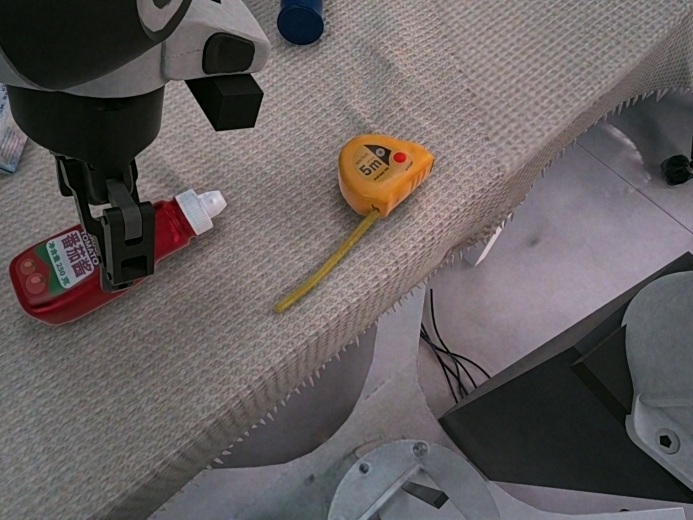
| depth at point (x=612, y=362) | 34.3 centimeters |
| camera-to-yellow tape measure located at (x=386, y=182) distance | 38.8 centimeters |
| point (x=254, y=45) depth value | 25.2 centimeters |
| point (x=184, y=243) distance from lens | 38.8 centimeters |
